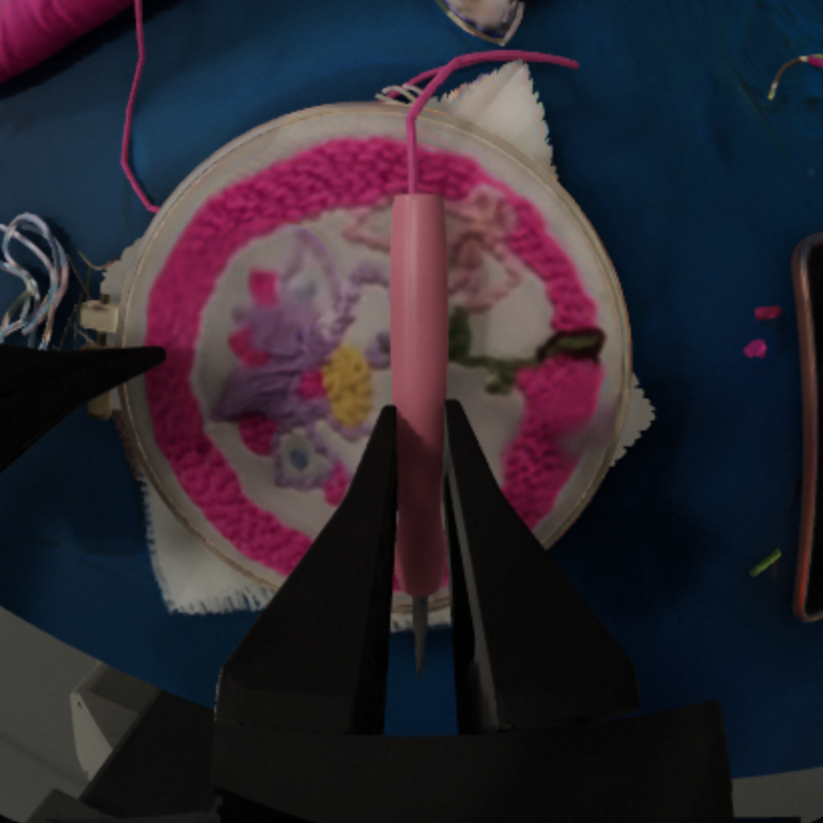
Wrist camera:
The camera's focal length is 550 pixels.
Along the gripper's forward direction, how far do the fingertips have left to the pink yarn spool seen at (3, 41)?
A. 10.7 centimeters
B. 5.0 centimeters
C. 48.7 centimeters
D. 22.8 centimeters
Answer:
A. 10.7 centimeters
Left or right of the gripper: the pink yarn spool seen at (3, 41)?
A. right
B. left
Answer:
B. left
